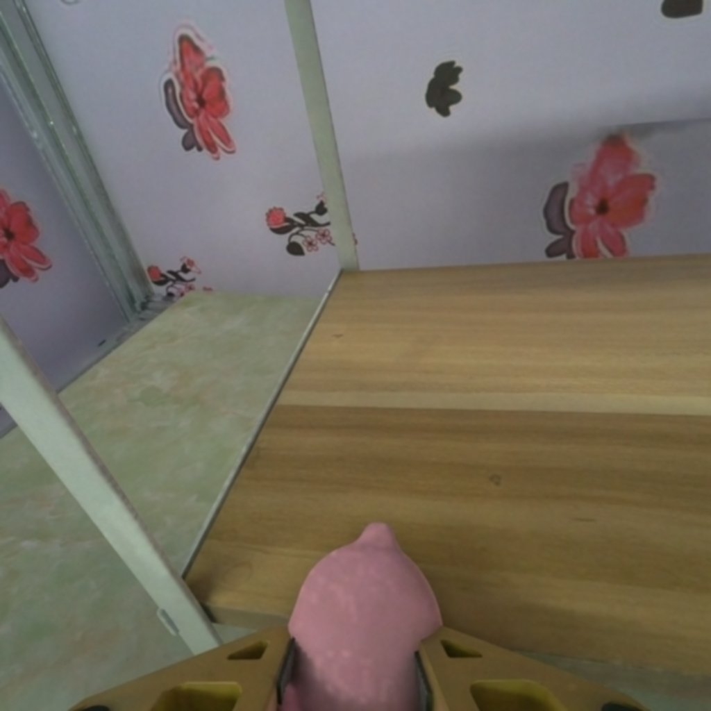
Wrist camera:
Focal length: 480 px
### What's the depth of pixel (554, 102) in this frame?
399 mm

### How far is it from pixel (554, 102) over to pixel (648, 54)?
69 mm

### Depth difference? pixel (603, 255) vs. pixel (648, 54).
93 mm

